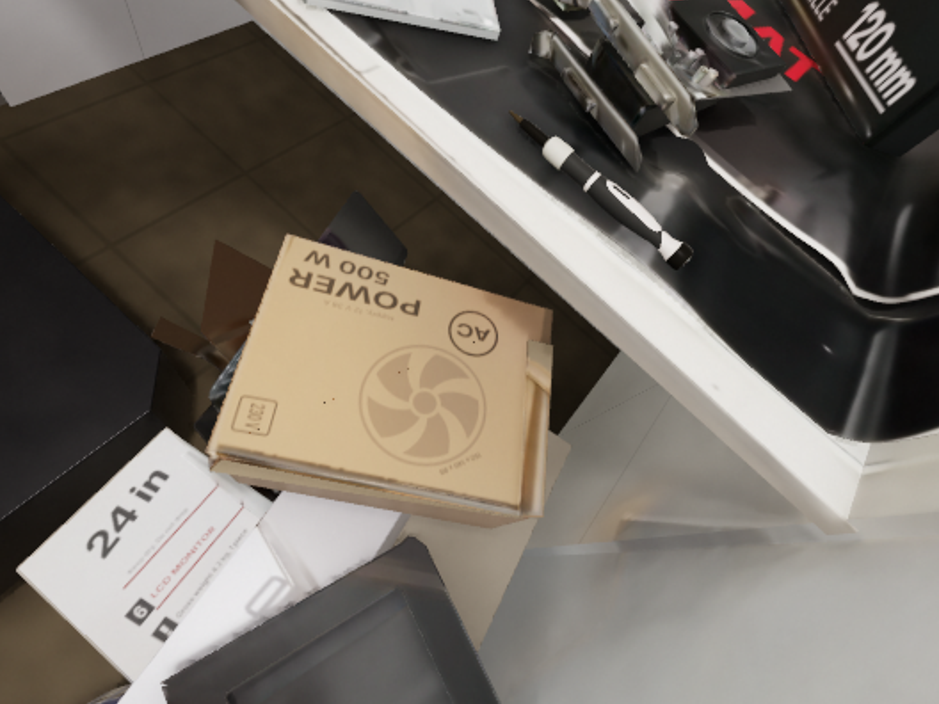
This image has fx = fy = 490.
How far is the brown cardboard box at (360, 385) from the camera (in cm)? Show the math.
True size ≈ 23.2 cm
Edge pixels: (241, 352), (547, 439)
Apparent size = √((547 - 241)² + (439 - 352)²) = 318 px
Depth = focal length × true size / apparent size = 490 × 23.2 / 318 = 35.7 cm
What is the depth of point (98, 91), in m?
1.052
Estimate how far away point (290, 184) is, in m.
1.107
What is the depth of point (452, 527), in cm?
45.7
